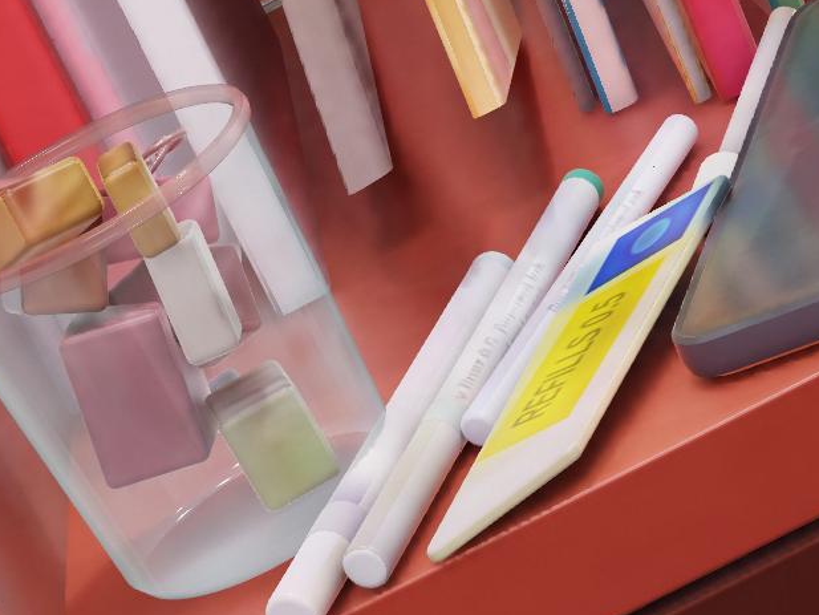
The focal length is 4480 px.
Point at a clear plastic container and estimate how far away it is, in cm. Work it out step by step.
Location: (205, 359)
Endpoints: (14, 420), (325, 281)
Size in the image = √((325 − 14)² + (420 − 281)²) = 341 px
Real size ≈ 6.2 cm
Depth = focal length × real size / size in the image = 4480 × 6.2 / 341 = 81.5 cm
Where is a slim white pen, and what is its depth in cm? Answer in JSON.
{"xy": [364, 570], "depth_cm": 78.9}
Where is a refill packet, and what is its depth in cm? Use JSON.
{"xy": [656, 245], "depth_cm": 84.6}
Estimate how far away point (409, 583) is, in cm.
79.0
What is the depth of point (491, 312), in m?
0.860
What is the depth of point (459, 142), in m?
0.995
